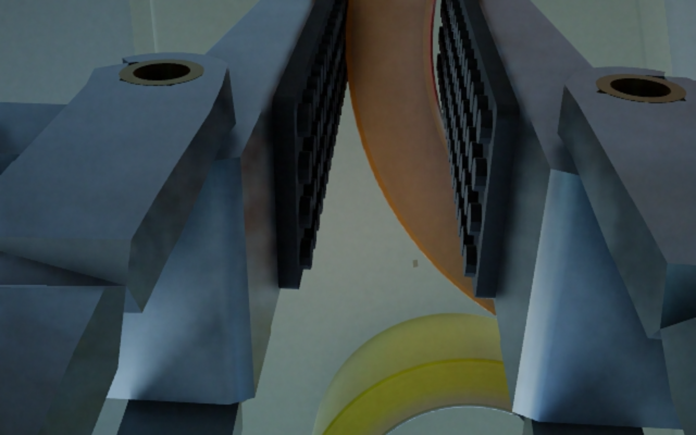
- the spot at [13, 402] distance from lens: 2.4 cm
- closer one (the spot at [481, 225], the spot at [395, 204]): the spot at [481, 225]
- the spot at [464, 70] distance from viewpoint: 8.3 cm
